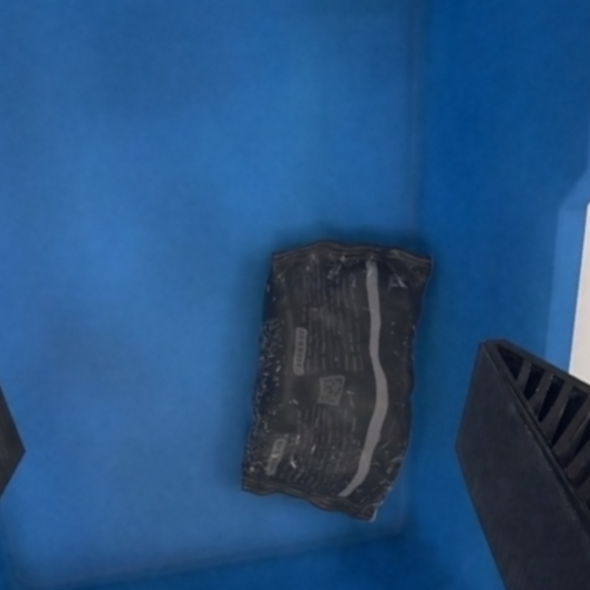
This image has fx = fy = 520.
Question: Which of the black packet at [360, 403] and pixel [547, 124] is the camera farther from?
Answer: The black packet at [360, 403].

Question: Which of pixel [541, 143] and pixel [468, 237] is the camera farther from?
Answer: Pixel [468, 237].

Question: Estimate depth: pixel [69, 354].
Answer: Approx. 20.8 cm.

Question: What's the depth of pixel [51, 258] in this frame?
Answer: Approx. 19.7 cm.

Question: Tell me how far into the scene pixel [151, 332] sits, measured from the camera.
Answer: Approx. 21.3 cm.

